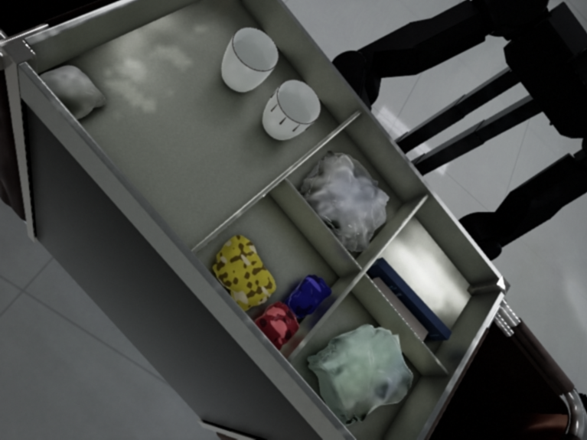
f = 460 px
Query: Looking at this photo, what's the depth of the point at (119, 61) (inches)? Just the number.
Result: 27.2
Query: I want to know how far the point at (554, 111) is from the yellow snack packet located at (235, 260). Give it in inches. Just the number.
Result: 31.4
Query: Where along the depth axis is the crumpled pale green plastic bag located at (369, 361), counting from the camera (inches)? Just the number.
Result: 26.8
